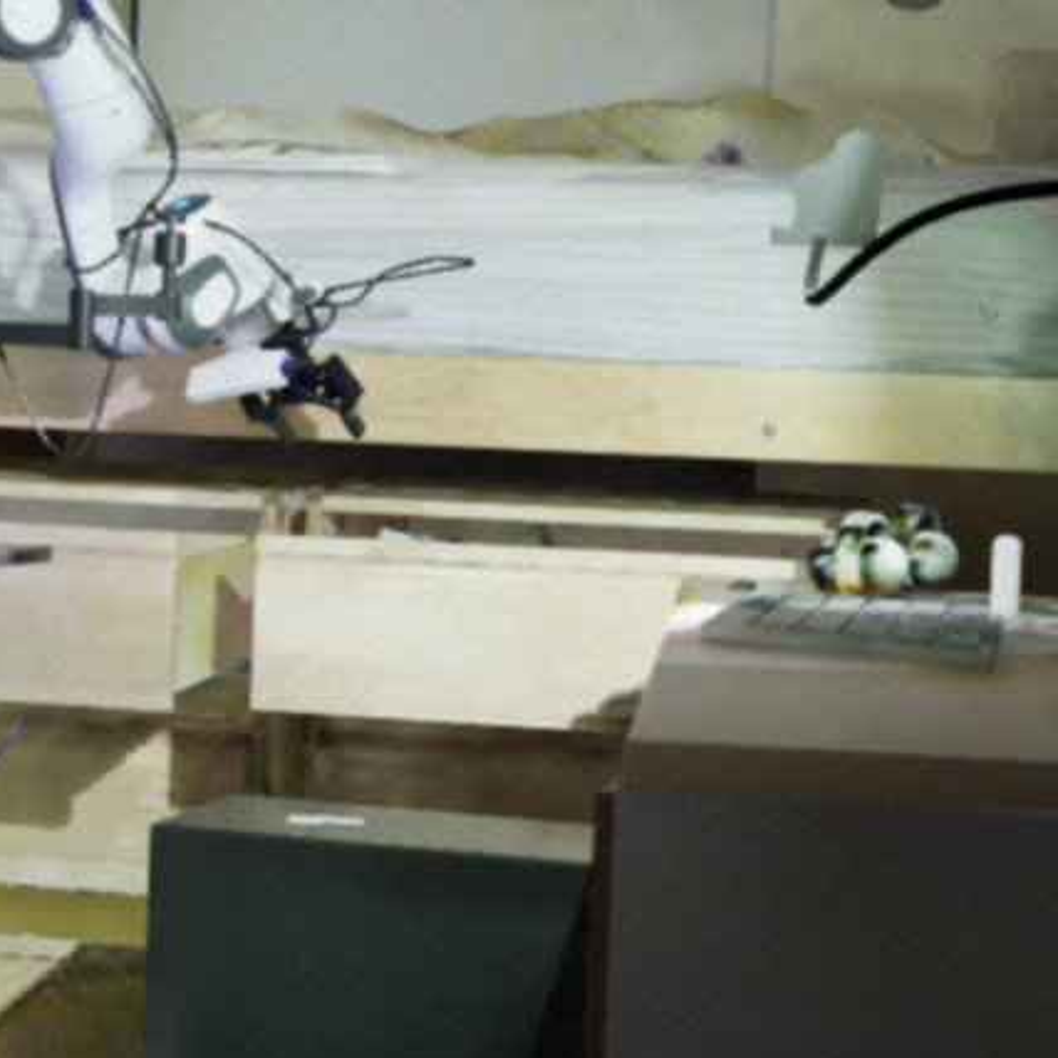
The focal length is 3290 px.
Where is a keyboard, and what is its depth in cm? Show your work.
Position in the image: (799, 618)
Opposite edges: (723, 609), (1000, 639)
Span in the image = sqrt((1000 - 723)^2 + (639 - 609)^2) = 279 px
Physical span ≈ 22.6 cm
Distance from the camera = focal length * physical span / span in the image = 3290 * 22.6 / 279 = 266.5 cm
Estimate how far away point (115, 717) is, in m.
4.171
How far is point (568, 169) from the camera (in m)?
4.011
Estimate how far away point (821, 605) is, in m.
2.773
